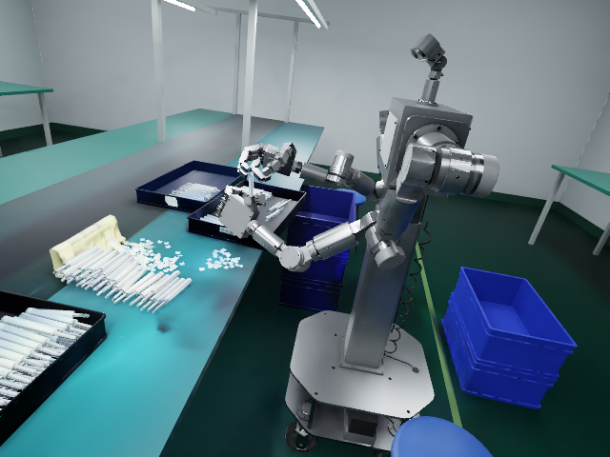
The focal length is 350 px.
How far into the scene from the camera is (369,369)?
1367mm

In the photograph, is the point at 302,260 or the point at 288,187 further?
the point at 288,187

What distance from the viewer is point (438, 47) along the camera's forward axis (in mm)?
940

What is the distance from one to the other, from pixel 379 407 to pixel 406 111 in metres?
0.981

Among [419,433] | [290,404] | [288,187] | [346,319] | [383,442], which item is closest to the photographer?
[419,433]

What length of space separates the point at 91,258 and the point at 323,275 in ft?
4.670

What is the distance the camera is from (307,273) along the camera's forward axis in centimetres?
220.5

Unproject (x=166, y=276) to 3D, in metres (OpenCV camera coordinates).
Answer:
(-0.394, 0.137, 1.003)

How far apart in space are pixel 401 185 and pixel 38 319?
80.7 centimetres

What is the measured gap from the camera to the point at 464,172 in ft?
2.189

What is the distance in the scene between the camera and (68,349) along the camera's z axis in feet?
2.199

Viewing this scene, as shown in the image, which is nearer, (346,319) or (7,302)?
(7,302)

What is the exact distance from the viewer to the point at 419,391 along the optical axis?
1318 mm

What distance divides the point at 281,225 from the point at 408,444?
0.819 m

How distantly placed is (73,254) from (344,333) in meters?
1.071

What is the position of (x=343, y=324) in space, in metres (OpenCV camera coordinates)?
(0.176, 0.437, 1.611)

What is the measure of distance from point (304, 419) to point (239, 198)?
884 mm

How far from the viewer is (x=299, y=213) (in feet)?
8.571

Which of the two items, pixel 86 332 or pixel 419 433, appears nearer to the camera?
pixel 86 332

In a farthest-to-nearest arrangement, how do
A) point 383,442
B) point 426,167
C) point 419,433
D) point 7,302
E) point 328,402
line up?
1. point 383,442
2. point 328,402
3. point 419,433
4. point 7,302
5. point 426,167

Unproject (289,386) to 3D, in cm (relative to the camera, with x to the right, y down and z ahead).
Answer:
(-6.6, 66.1, 148.0)

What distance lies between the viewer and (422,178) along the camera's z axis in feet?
2.256

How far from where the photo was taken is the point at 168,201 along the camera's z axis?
56.47 inches
